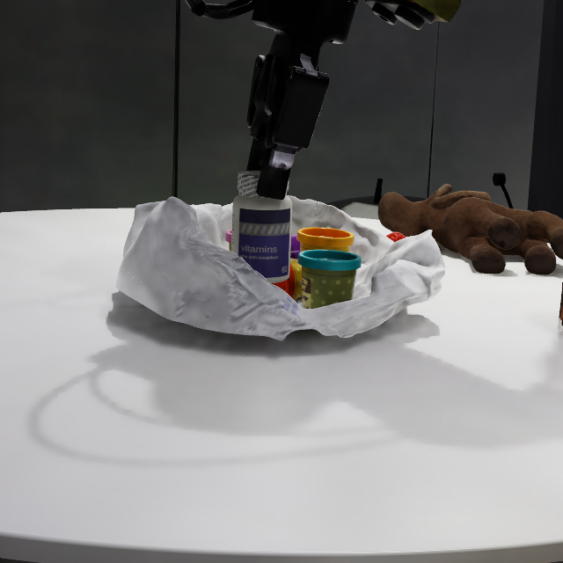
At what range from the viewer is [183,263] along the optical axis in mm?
952

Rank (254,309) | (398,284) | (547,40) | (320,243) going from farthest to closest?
(547,40)
(320,243)
(398,284)
(254,309)

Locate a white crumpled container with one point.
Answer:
(180, 268)

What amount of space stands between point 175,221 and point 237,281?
0.078m

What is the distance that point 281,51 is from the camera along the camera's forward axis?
96.9 centimetres

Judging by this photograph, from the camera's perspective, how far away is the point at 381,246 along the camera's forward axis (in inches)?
45.84

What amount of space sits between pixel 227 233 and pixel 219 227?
0.097 meters

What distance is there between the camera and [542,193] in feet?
8.781

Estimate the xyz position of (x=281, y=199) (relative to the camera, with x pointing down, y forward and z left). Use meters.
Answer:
(-0.063, 0.973, 0.000)

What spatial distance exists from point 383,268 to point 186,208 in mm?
187

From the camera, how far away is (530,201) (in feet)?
8.938

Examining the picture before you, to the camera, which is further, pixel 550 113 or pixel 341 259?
pixel 550 113

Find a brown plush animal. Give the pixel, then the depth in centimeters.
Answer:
[487, 234], 128.1 centimeters

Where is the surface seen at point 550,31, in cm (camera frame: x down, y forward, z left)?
(-51.4, 261.9, -55.2)

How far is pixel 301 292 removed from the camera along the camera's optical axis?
41.33 inches

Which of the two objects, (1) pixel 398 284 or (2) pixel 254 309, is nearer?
(2) pixel 254 309

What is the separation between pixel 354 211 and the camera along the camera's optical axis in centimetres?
293.2

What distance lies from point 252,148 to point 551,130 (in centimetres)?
175.3

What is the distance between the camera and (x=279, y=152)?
95.1cm
